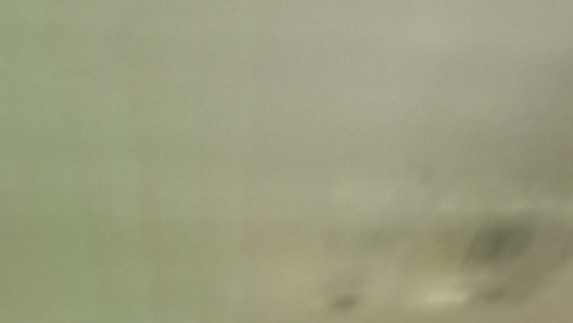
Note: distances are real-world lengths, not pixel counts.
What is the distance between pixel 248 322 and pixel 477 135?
133mm

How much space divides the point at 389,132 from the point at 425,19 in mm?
44

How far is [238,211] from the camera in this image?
0.805 feet

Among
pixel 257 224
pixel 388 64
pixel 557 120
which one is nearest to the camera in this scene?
pixel 388 64

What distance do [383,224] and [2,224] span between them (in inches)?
5.29

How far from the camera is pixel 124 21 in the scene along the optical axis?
18.1 cm

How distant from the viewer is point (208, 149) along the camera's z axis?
22.0 centimetres

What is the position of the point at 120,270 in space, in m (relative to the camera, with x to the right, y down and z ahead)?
(-0.063, 0.041, 0.264)

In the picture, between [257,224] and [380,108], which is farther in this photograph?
[257,224]

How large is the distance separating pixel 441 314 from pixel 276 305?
0.253 feet

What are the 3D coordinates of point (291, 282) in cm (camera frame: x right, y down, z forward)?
(0.2, 4.9, 28.3)

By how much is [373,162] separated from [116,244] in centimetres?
9.7

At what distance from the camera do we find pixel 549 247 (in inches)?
11.17

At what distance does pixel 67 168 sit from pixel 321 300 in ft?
0.414

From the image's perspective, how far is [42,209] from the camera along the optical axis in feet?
0.765

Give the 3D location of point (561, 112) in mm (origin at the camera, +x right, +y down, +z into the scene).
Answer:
(90, -16, 225)

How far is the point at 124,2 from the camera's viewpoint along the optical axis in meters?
0.177

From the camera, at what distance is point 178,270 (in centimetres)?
26.8

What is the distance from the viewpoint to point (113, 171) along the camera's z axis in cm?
22.3

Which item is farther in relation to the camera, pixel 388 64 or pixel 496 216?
pixel 496 216

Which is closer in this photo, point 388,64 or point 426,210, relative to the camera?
point 388,64

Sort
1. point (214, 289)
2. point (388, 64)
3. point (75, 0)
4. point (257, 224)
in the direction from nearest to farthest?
1. point (75, 0)
2. point (388, 64)
3. point (257, 224)
4. point (214, 289)

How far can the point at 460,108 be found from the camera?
219mm
